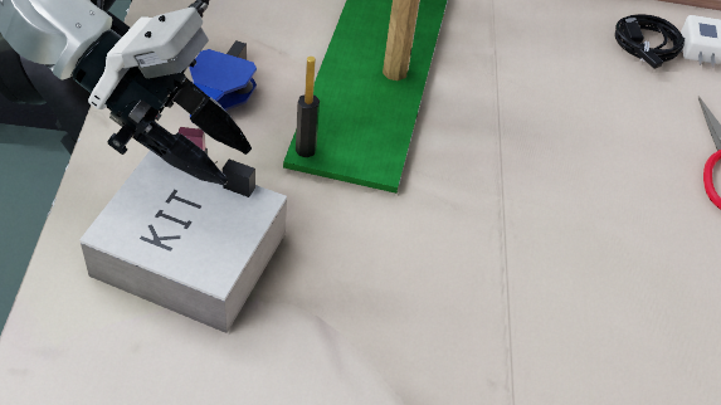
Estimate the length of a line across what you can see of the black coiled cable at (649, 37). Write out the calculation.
True size ~ 7.0 cm
Edge pixels: (620, 19), (677, 55)
Size in pixels = sqrt((677 - 620)**2 + (55 - 19)**2) = 67 px
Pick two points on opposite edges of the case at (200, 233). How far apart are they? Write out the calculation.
True size ~ 13.6 cm
Edge pixels: (112, 197), (268, 262)
Size in pixels = sqrt((268 - 112)**2 + (262 - 197)**2) = 169 px
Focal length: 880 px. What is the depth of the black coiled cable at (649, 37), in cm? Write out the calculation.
Depth = focal length * true size / size in pixels = 880 * 7.0 / 67 = 91.9 cm
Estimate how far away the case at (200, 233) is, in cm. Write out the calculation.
Depth = focal length * true size / size in pixels = 880 * 13.6 / 169 = 70.8 cm
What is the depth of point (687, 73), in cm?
91.4
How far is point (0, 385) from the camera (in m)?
0.65
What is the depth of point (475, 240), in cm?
75.8
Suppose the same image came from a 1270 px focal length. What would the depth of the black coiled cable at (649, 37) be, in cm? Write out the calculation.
Depth = focal length * true size / size in pixels = 1270 * 7.0 / 67 = 132.7 cm
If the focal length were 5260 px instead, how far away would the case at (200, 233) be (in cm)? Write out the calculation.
Depth = focal length * true size / size in pixels = 5260 * 13.6 / 169 = 423.3 cm
